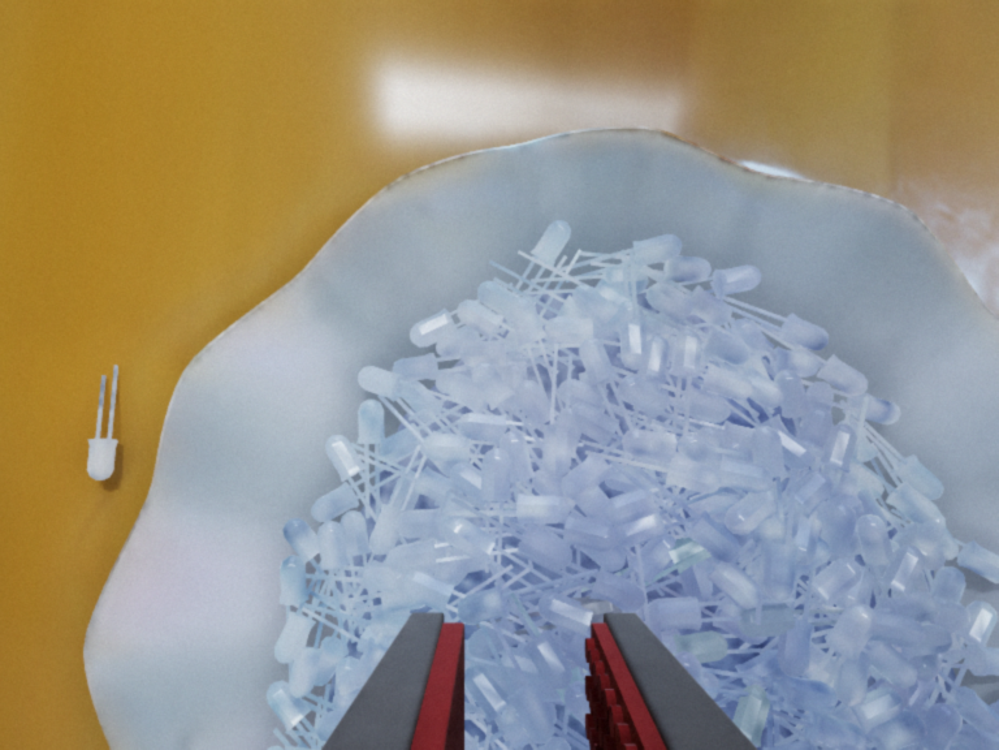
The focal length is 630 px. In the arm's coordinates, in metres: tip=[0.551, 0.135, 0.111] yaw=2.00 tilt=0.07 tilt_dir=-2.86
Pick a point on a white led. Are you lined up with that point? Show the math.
White led: at (100, 447)
Spot straight below the gripper: (518, 658)
Offset right in the image ≈ -0.088 m
Offset up in the image ≈ 0.036 m
Image right, in the arm's axes = (cos(yaw), sin(yaw)) = (cos(2.00), sin(2.00)) = (-0.416, 0.909)
Image up, in the arm's axes = (-sin(yaw), cos(yaw)) = (-0.909, -0.416)
Move = offset right × image right + offset up × image up = -0.088 × (-0.416, 0.909) + 0.036 × (-0.909, -0.416) = (0.004, -0.095) m
New position = tip + move = (0.551, 0.135) + (0.004, -0.095) = (0.555, 0.040) m
Distance to move = √(0.004² + (-0.095)²) = 0.095 m
Lined up (within 0.02 m)? 0.095 ≥ 0.02, so no
